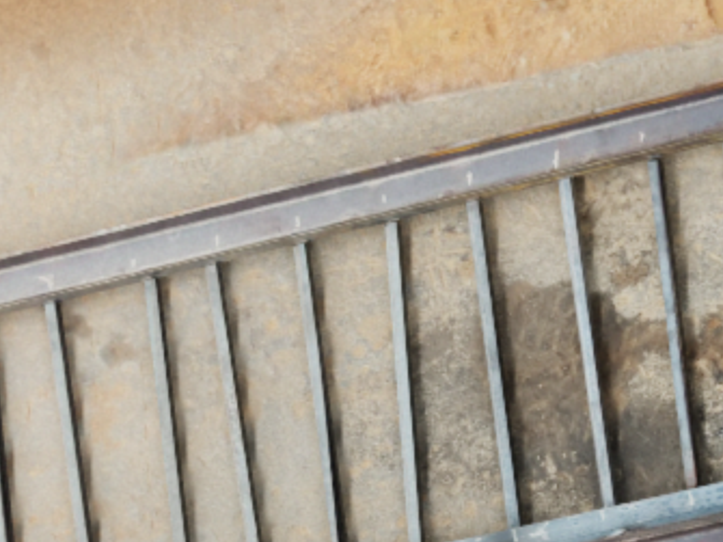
(1) need distance point (508, 435) to point (553, 119)
1. 0.5 ft
2. 1.5 ft
3. 0.9 ft
Solution: 3.
(2) Range to point (229, 329)?
1. 15.5 ft
2. 24.8 ft
Solution: 1.
(3) Point (350, 214) is how far from the camera?
1. 15.4 ft
2. 28.7 ft
Solution: 1.
(4) So how far away from us is point (663, 290) in this picture?
1. 27.6 ft
2. 50.6 ft
3. 15.1 ft
Solution: 3.
(5) How far away does point (508, 435) sit from the point where this was shot?
1. 15.1 ft
2. 64.2 ft
3. 7.3 ft
4. 31.2 ft
Solution: 1.
(6) Compute the depth of point (553, 119) in camera coordinates.
1. 15.2 ft
2. 7.6 ft
3. 30.4 ft
Solution: 1.
(7) Compute the depth of point (678, 150) in camera coordinates.
1. 15.2 ft
2. 9.0 ft
Solution: 1.
(8) Estimate depth: point (562, 199).
1. 15.3 ft
2. 33.2 ft
Solution: 1.
